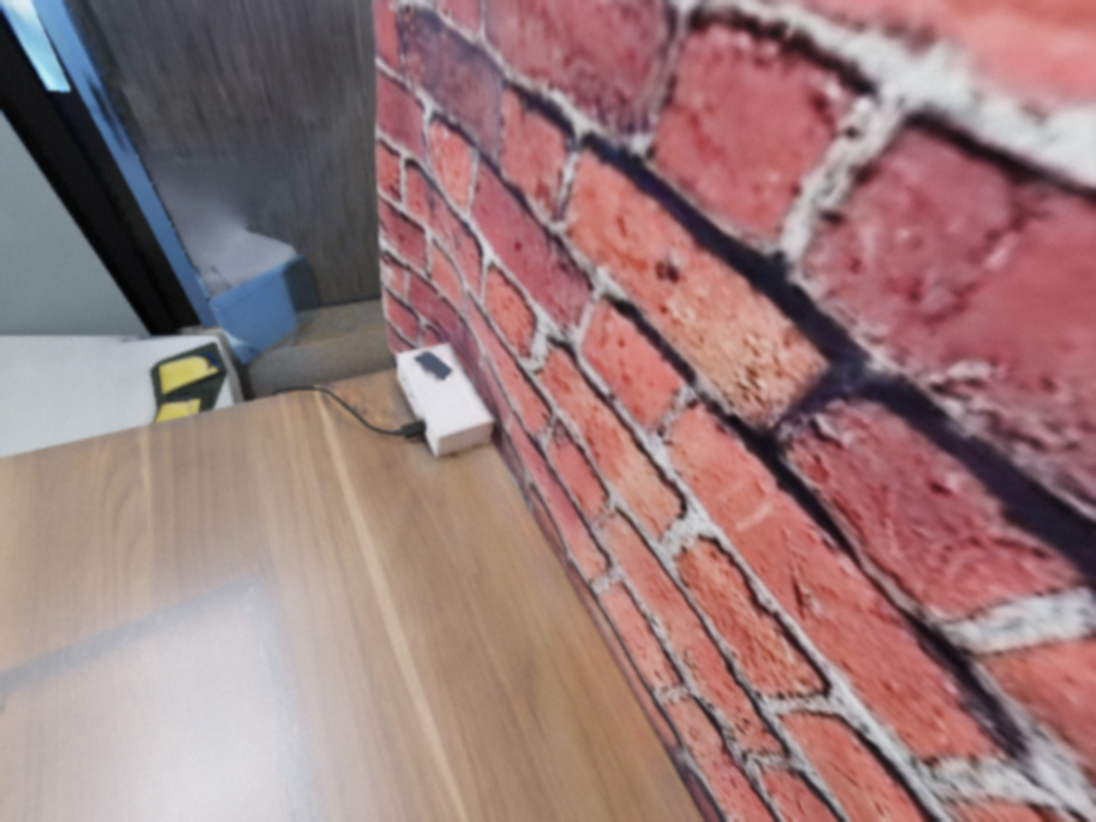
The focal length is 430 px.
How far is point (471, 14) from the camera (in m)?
0.32
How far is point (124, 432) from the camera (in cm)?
45.4
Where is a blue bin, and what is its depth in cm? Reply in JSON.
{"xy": [276, 314], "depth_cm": 157.4}
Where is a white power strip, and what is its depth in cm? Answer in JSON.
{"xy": [451, 413], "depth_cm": 50.3}
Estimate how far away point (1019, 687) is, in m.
0.15
